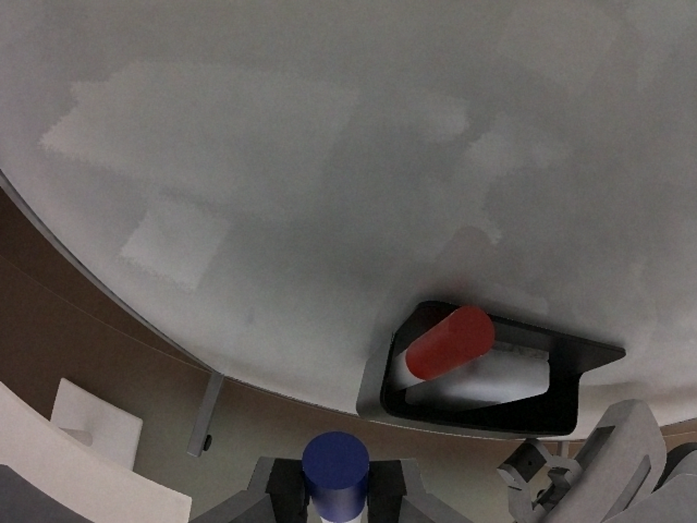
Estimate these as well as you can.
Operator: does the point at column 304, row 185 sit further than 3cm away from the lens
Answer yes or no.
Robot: yes
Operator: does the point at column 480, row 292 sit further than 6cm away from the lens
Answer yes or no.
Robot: yes
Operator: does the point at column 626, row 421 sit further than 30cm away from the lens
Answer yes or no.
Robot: no
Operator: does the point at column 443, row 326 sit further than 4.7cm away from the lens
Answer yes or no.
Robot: yes
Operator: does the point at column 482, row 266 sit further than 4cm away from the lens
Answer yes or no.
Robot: yes
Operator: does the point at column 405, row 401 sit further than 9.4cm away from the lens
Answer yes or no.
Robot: yes
